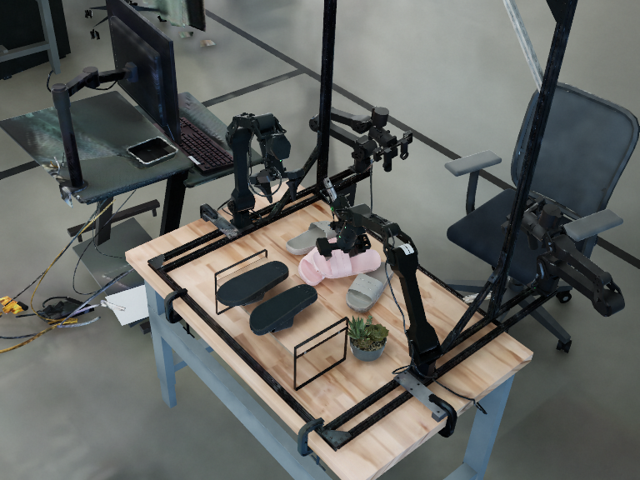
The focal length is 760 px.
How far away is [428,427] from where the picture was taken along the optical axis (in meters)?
2.167

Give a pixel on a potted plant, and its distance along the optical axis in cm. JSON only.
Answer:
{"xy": [366, 338], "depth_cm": 232.6}

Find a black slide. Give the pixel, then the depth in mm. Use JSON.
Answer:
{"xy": [270, 274], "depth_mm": 2322}

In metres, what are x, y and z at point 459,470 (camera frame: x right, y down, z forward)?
(0.504, 0.833, 2.756)

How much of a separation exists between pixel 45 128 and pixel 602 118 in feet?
7.491

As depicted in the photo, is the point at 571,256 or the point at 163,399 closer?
the point at 571,256

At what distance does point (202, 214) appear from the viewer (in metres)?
2.863

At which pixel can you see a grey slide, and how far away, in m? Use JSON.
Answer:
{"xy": [370, 282], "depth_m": 2.547}

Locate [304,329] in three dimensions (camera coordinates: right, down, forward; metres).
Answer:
(-0.045, 0.264, 2.244)

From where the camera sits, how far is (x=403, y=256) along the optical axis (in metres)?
2.172

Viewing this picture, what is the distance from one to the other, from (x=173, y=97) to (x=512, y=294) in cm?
186.3

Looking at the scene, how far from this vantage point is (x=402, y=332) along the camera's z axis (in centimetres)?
245.4

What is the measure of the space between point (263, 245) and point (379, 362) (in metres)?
0.673

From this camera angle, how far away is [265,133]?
2.310m

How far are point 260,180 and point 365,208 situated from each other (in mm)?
335

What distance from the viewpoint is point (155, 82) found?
2.704 meters

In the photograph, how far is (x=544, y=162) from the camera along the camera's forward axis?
3.408 m

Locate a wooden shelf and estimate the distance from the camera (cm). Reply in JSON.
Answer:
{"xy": [312, 333], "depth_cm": 223.3}

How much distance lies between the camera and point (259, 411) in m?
2.523

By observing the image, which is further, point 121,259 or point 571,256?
point 121,259

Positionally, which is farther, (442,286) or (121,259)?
(121,259)
